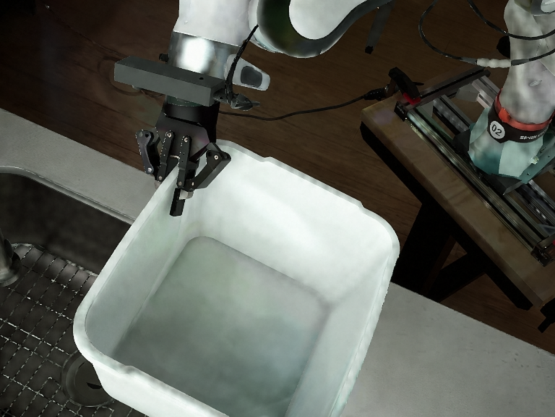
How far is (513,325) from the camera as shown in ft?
7.28

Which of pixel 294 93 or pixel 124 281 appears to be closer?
pixel 124 281

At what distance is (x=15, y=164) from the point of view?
1.25 m

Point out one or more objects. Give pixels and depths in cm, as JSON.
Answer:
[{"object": "sink bottom grid", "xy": [6, 410], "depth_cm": 121.0}]

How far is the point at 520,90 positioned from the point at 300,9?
29.04 inches

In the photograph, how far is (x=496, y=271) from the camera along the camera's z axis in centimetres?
151.2

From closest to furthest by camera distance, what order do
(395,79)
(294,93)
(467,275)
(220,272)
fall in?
(220,272) → (395,79) → (467,275) → (294,93)

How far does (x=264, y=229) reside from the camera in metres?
1.03

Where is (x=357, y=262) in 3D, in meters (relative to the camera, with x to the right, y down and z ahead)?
(0.114, 0.077, 0.995)

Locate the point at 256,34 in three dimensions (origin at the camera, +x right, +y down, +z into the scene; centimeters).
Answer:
(-2.5, -21.4, 86.1)

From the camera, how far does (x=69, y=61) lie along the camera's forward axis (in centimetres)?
269.7

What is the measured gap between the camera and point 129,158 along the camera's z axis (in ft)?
8.03

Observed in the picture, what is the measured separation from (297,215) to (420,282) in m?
0.91

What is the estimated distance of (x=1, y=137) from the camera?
4.209ft

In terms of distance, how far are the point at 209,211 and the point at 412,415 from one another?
0.43 m

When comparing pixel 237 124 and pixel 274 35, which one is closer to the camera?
pixel 274 35

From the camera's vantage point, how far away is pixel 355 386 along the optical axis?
1072mm

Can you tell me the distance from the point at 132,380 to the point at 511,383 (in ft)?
2.14
